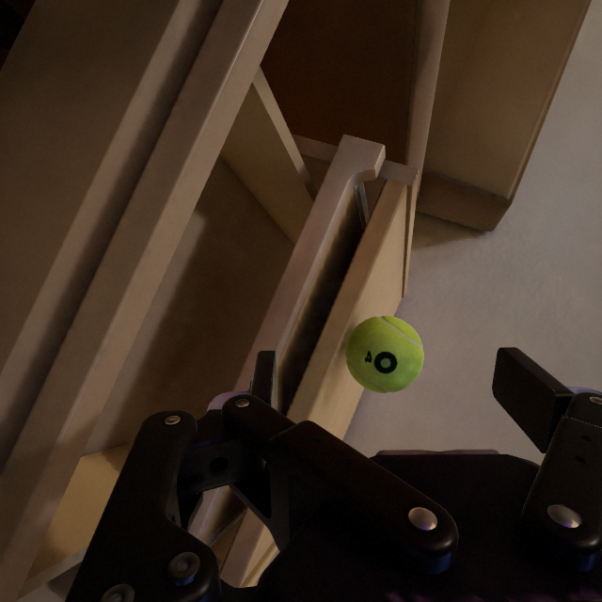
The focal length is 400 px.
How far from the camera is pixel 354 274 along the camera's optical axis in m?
0.335

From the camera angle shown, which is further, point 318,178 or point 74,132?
point 318,178

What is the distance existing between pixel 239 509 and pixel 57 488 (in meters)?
0.272

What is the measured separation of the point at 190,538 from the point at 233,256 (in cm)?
42.7

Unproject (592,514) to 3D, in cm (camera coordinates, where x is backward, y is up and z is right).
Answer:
(-6.9, -3.7, 5.1)

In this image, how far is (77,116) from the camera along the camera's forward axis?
0.630 feet

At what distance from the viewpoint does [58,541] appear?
0.254 metres

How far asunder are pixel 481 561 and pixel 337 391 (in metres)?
0.364

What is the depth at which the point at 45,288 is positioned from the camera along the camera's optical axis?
18.0 centimetres

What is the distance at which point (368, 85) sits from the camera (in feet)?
1.360

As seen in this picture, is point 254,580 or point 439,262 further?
point 439,262

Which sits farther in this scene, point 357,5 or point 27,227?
point 357,5

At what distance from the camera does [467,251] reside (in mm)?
854

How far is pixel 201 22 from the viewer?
0.196m

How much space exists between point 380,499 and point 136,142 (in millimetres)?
187

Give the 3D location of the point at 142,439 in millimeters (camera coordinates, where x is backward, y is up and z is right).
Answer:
(-98, -34, -39)

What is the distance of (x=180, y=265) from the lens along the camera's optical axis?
390 millimetres
